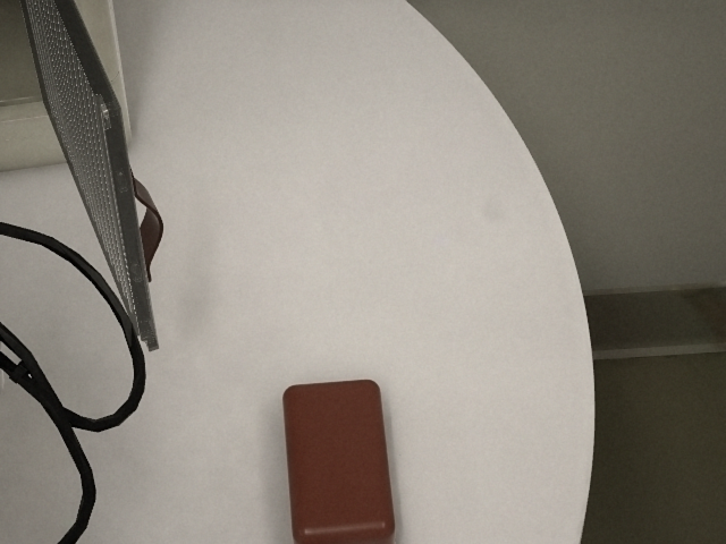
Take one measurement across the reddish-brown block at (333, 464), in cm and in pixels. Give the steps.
Physical size: about 5.4 cm
Opposite edges: (287, 468), (387, 460)
Size in pixels = sqrt((387 - 287)^2 + (468 - 460)^2) = 100 px
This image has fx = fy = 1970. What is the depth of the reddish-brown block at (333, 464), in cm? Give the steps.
Depth = focal length * physical size / size in pixels = 1970 * 5.4 / 100 = 106.4 cm
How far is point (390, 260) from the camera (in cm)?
117.9
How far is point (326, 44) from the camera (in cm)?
128.4
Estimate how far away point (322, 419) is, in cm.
107.0
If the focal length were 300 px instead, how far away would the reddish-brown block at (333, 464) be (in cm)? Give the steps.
Depth = focal length * physical size / size in pixels = 300 * 5.4 / 100 = 16.2 cm
